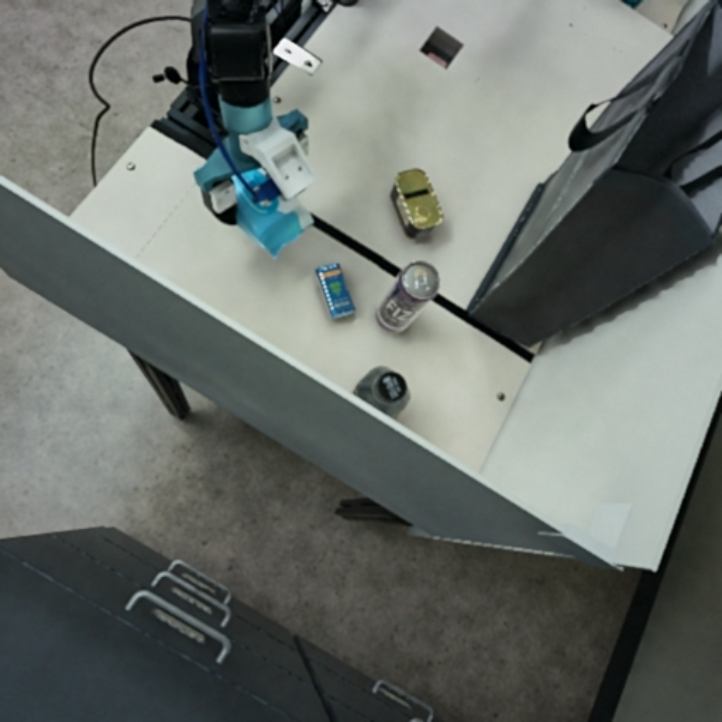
Query: distance from camera to the blue box at 332,292 in m? No need to be exact. Answer in JSON.
Result: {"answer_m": 0.89}
Query: Say the depth of the slim purple drink can at 389,317. Report lengths in m. No need to be exact. Answer in JSON.
Result: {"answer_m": 0.86}
Query: Which sits closer to the camera, the meat can at 412,217 or the dark grey bag at 611,237, in this frame? Answer in JSON.
Result: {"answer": "dark grey bag"}
Query: Estimate depth: point 295,547. Report lengths in m. No need to be exact. Answer in JSON.
Result: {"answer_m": 1.58}
Query: Tell me the distance from the camera to point 647,155. Report lengths in m. No need to be exact. Answer in JSON.
Result: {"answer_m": 0.86}
